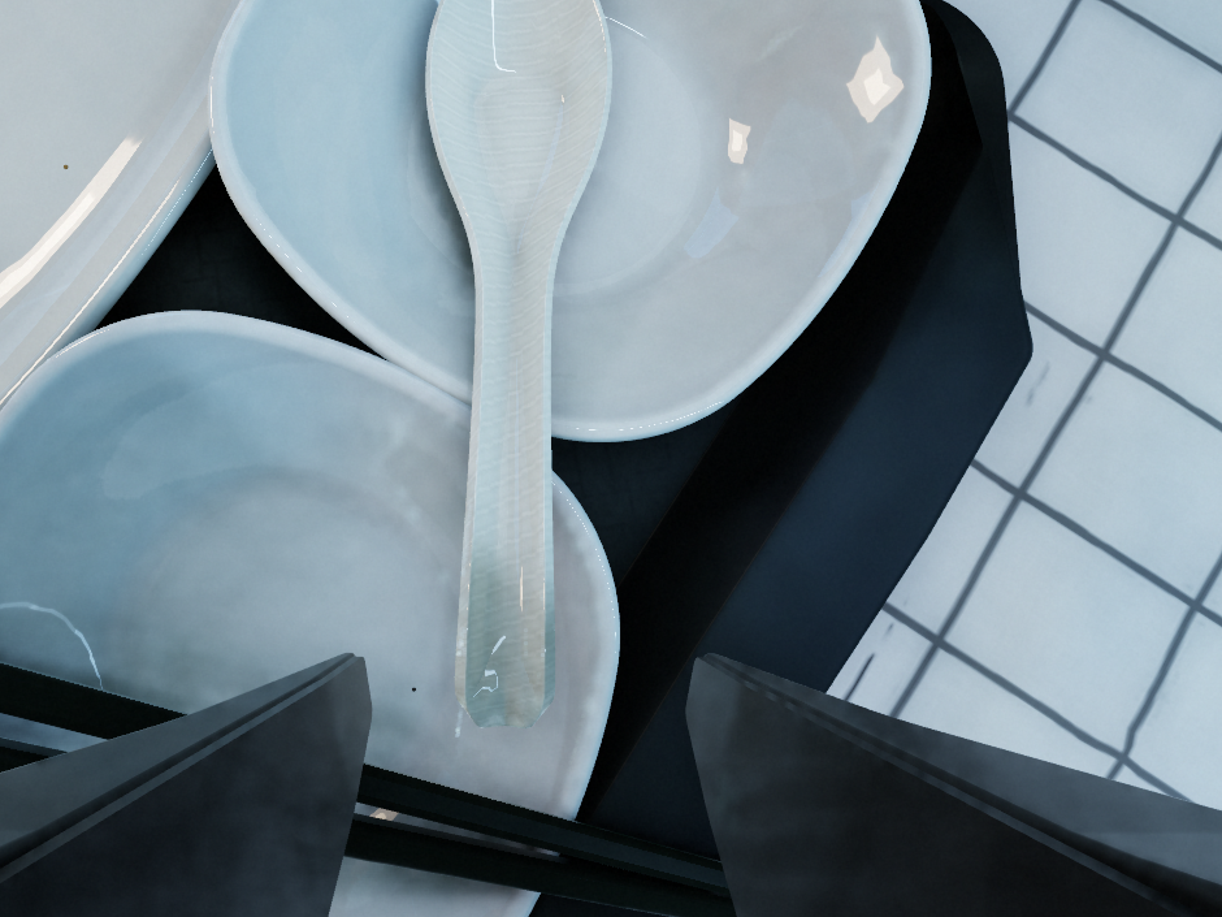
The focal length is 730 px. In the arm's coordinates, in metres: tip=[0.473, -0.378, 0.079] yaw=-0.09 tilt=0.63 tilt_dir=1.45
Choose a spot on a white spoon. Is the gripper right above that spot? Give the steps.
White spoon: at (507, 187)
Going straight down, the gripper lands at: (525, 654)
Offset right in the image ≈ -0.002 m
Offset up in the image ≈ 0.089 m
Image right, in the arm's axes = (cos(yaw), sin(yaw)) = (cos(-0.09), sin(-0.09)) = (0.996, -0.090)
Image up, in the arm's axes = (-sin(yaw), cos(yaw)) = (0.090, 0.996)
Move = offset right × image right + offset up × image up = -0.002 × (0.996, -0.090) + 0.089 × (0.090, 0.996) = (0.006, 0.089) m
Goal = tip + move = (0.473, -0.378) + (0.006, 0.089) = (0.479, -0.289) m
Distance to move = √(0.006² + 0.089²) = 0.089 m
Lined up (within 0.02 m)? 0.089 ≥ 0.02, so no
